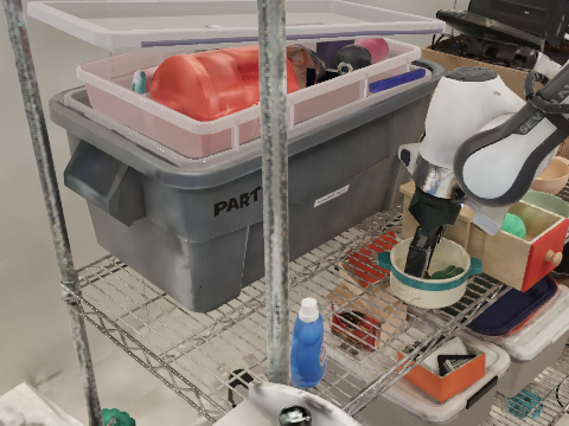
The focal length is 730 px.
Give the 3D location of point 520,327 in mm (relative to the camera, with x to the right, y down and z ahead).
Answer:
(546, 264, 1686)

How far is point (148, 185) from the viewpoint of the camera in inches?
40.88

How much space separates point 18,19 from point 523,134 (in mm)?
669

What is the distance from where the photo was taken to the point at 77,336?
1.241 m

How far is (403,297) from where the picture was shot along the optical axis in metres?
1.136

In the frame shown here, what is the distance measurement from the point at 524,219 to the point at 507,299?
0.556m

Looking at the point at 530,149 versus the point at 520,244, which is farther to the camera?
the point at 520,244

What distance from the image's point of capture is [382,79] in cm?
114.0

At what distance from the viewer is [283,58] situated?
643 mm

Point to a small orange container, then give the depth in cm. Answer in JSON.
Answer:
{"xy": [445, 382], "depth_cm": 150.0}

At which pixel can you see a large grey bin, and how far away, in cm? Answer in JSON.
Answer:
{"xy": [172, 239], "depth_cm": 106.0}

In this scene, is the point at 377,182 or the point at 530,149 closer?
the point at 530,149

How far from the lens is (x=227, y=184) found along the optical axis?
1007mm

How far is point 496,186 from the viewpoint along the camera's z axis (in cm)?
88.7

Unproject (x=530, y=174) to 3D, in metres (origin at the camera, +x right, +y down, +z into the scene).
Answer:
(0.295, -0.046, 0.875)

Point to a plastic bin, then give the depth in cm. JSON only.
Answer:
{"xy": [75, 101], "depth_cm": 113.7}

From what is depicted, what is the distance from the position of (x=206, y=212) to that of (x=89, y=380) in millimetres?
480

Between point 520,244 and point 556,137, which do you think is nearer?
point 556,137

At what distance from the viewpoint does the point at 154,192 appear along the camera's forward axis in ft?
3.392

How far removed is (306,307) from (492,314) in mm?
892
